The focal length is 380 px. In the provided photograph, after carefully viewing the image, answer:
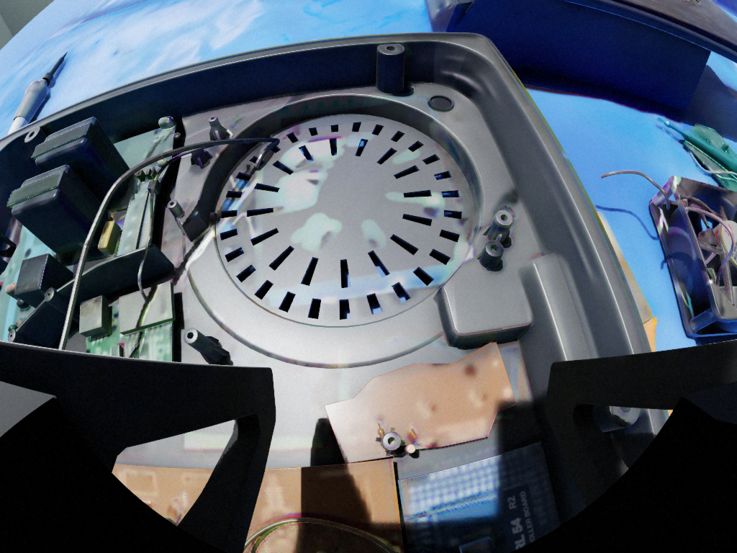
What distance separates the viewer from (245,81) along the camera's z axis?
0.164 metres

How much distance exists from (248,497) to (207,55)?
289 mm

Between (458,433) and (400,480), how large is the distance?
0.078 feet

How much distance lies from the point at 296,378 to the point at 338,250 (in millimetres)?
52

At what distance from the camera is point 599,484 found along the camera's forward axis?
60 mm

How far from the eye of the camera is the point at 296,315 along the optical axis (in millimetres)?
136

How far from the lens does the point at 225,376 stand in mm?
59

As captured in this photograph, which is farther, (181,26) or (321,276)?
(181,26)

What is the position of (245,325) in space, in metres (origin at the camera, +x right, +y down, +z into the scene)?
(-0.045, 0.018, 0.133)

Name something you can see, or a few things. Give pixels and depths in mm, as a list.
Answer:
- thin dark wire (151, 227): 128 mm
- small brown board (445, 392): 120 mm
- soldering iron (29, 107): 214 mm
- teal rod (730, 163): 177 mm
- black cooling fan (699, 292): 133 mm

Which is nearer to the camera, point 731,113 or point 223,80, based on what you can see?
point 223,80

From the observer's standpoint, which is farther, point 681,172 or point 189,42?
point 189,42

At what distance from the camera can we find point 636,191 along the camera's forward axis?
0.573ft

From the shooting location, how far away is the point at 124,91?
5.96 inches

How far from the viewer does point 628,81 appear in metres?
0.208

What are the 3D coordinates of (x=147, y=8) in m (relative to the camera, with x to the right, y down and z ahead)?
(-0.250, -0.304, 0.305)

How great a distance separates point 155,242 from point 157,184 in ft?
0.088

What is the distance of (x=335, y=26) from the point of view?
24.7 cm
